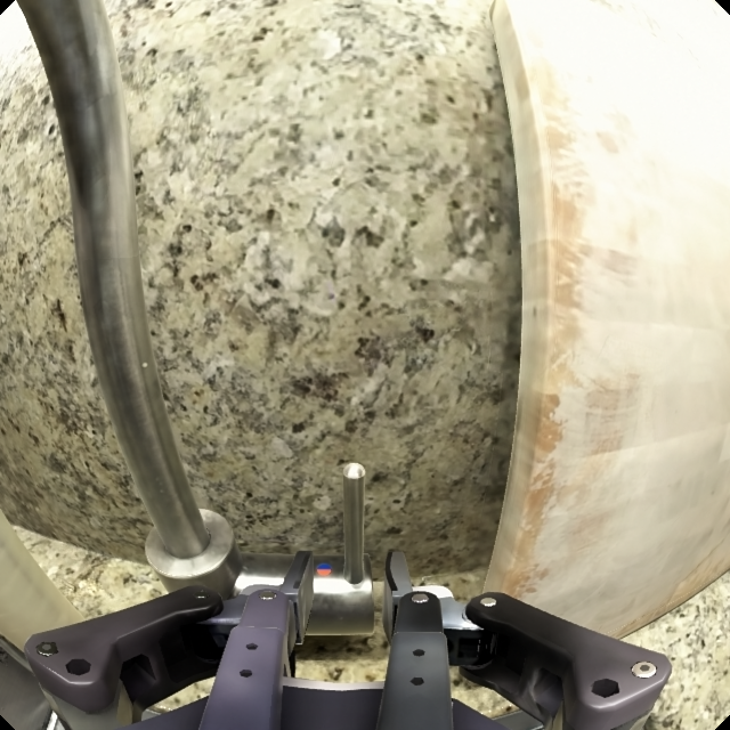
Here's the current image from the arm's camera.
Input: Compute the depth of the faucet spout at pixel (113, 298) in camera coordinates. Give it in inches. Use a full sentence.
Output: The camera is separated from the faucet spout at pixel (113, 298) by 4 in.
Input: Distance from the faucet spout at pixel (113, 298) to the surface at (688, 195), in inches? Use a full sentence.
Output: The distance of the surface at (688, 195) from the faucet spout at pixel (113, 298) is about 9 in.
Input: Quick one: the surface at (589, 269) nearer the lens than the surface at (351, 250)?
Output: yes
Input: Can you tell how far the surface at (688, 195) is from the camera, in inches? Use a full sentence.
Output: Looking through the camera, the surface at (688, 195) is about 4 in away.
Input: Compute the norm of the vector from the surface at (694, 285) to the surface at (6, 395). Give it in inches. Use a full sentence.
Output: The actual distance between the surface at (694, 285) and the surface at (6, 395) is close to 16 in.
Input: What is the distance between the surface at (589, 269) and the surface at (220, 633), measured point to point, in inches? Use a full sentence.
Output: In the real scene, the surface at (589, 269) and the surface at (220, 633) are separated by 6 in, point to point.
